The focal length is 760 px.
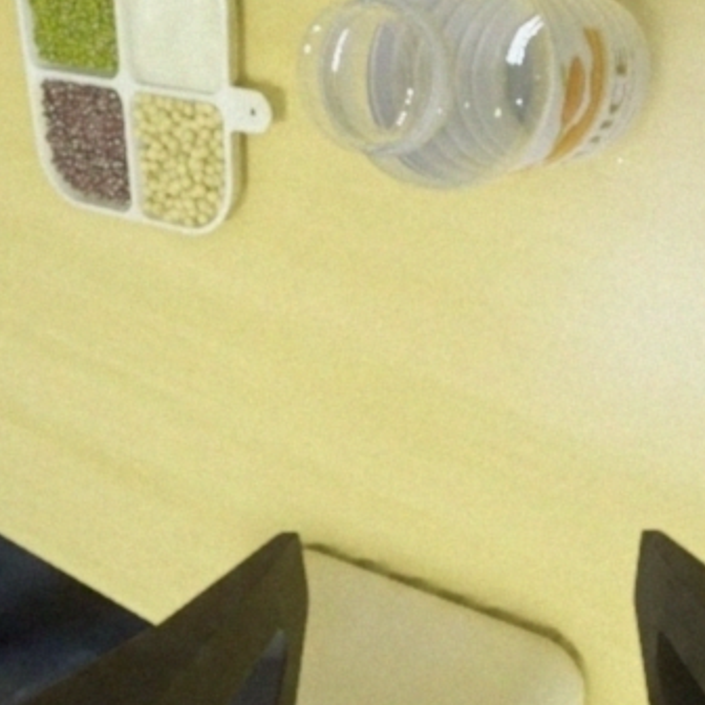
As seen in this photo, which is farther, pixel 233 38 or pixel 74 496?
pixel 74 496

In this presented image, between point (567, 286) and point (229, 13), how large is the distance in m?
0.236

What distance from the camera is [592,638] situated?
1.466 ft

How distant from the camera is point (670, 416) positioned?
381 millimetres

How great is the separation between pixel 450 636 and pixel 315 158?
11.66 inches

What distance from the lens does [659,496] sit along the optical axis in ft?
1.301

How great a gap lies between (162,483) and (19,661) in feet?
1.120

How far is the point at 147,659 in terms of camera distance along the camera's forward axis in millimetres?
73

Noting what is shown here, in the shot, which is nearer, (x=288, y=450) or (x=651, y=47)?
(x=651, y=47)

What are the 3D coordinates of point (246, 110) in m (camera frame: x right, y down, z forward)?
(-0.056, -0.132, 0.447)

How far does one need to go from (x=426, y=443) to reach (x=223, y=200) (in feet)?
0.625

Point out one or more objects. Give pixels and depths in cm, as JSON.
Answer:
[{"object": "juice bottle", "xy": [464, 89], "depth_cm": 22.4}, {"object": "white divided tray", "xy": [133, 95], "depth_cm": 49.1}]

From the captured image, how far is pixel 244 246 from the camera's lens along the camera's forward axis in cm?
50.6

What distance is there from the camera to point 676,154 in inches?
13.64

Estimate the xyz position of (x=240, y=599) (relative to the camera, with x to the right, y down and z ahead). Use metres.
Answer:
(-0.012, 0.028, 0.086)

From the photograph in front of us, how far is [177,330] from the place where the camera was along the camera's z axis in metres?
0.563

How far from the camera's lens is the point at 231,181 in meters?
0.470

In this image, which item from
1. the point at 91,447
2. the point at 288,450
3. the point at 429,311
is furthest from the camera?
the point at 91,447
